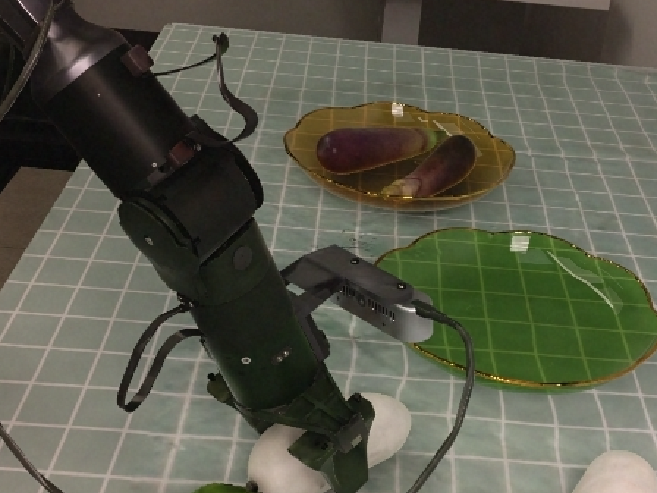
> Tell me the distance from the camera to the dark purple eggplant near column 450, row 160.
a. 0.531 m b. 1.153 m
b
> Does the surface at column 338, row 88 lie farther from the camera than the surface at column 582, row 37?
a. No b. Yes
a
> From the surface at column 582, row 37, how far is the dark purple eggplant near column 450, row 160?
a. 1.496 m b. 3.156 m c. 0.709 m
a
